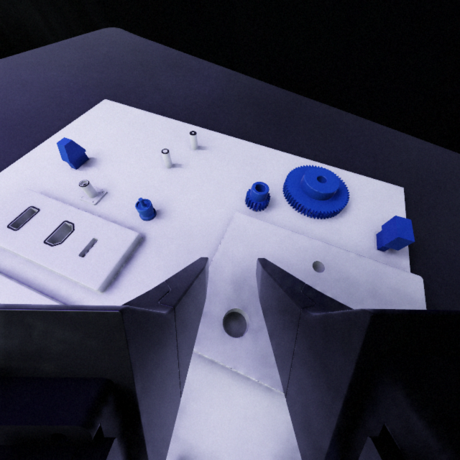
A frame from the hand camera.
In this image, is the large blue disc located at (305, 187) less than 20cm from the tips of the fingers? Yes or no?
yes

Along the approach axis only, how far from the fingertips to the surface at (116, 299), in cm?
2.4cm

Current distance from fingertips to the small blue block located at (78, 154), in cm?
19.9cm

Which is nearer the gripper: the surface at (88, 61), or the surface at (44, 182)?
the surface at (44, 182)

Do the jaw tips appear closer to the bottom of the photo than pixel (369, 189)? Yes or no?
yes

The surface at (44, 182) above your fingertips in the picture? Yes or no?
yes

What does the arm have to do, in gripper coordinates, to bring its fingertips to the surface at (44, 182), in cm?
17.9cm left, 3.5cm up and 10.4cm forward

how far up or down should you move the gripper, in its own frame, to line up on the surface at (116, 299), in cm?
3.9cm down

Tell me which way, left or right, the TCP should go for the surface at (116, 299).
left

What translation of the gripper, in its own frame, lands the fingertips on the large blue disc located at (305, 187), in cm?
7.0cm right, 3.1cm up and 9.2cm forward

